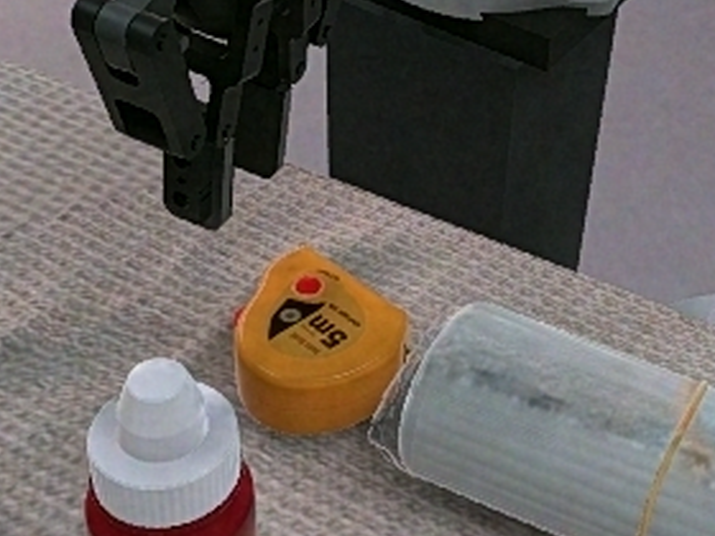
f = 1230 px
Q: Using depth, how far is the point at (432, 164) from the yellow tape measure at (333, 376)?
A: 338 millimeters
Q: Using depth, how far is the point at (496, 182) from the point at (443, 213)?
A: 59 millimeters
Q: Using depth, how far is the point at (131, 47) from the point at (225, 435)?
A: 104 millimeters
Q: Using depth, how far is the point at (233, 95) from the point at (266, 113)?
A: 46 millimeters
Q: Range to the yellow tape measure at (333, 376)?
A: 486 millimeters
